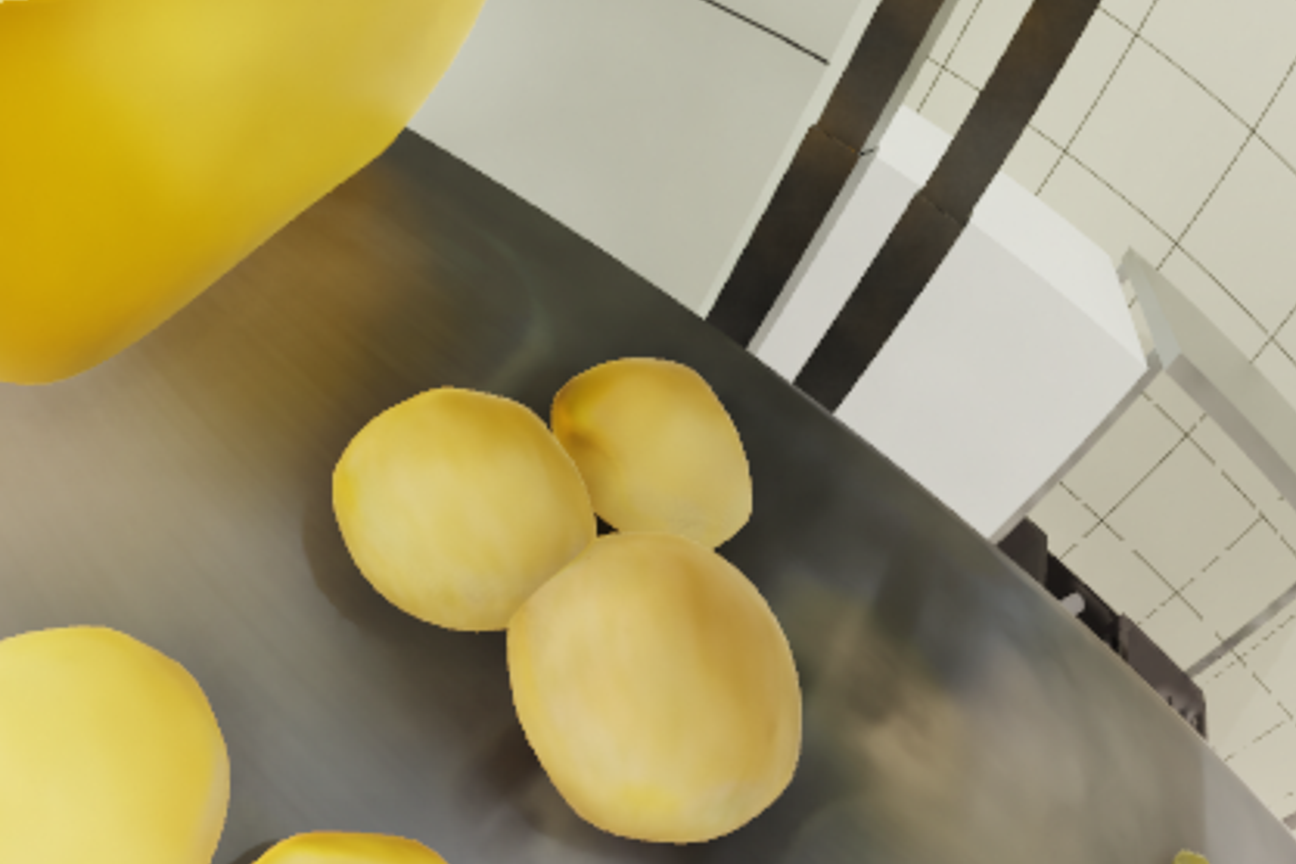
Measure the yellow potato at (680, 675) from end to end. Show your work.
Actual size ≈ 4.0 cm
Endpoints: (534, 748), (779, 626)
Apparent size = √((779 - 534)² + (748 - 626)²) = 274 px
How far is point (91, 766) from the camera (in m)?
0.06
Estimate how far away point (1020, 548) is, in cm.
138.4
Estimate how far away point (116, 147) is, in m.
0.08
